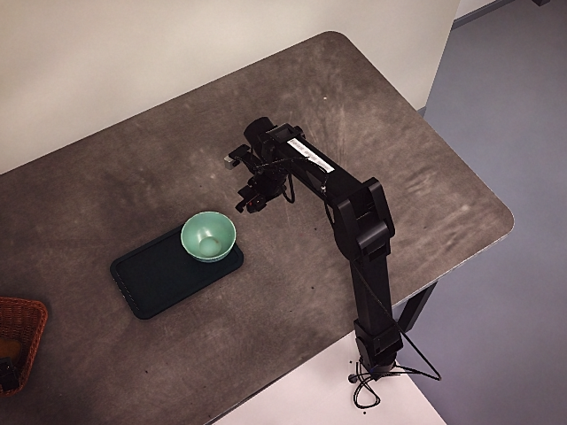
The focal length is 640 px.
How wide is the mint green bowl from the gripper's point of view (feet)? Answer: 0.4
